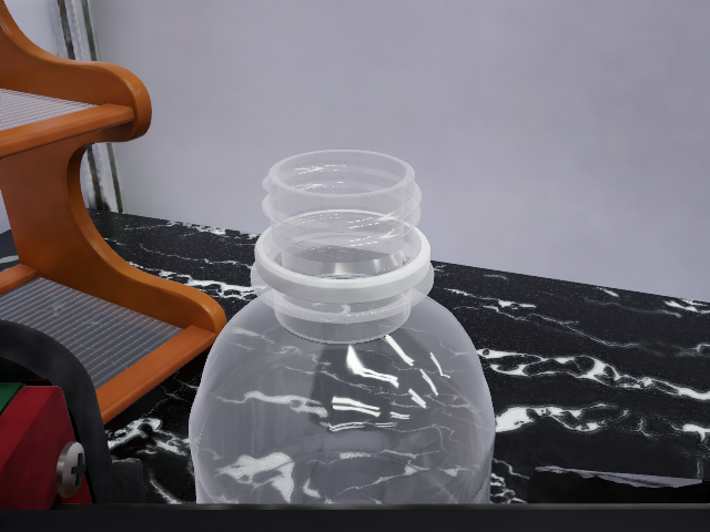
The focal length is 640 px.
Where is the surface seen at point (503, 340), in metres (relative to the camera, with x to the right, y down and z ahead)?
(0.100, 0.051, 0.432)

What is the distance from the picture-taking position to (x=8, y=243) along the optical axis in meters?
0.56

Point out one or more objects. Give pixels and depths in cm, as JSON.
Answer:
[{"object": "clear bottle", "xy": [341, 407], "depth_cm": 10.3}]

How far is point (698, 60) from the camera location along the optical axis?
1.514 ft

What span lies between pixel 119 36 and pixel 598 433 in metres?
0.54

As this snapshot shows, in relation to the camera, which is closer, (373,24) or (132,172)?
(373,24)

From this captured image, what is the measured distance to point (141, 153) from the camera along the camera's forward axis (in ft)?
2.17

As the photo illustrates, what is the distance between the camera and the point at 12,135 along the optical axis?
0.996ft

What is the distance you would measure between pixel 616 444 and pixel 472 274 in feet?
0.65

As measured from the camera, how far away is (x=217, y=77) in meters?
0.59

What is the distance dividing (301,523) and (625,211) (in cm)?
55.4

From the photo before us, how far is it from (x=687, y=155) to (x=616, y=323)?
0.491ft

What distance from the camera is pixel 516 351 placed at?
420mm

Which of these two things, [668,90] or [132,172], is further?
[132,172]

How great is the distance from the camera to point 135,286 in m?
0.42

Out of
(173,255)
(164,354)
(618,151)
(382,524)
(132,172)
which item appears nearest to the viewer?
(382,524)

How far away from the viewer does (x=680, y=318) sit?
0.46 m

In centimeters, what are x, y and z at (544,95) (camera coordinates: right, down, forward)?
(15.0, -13.5, 50.7)
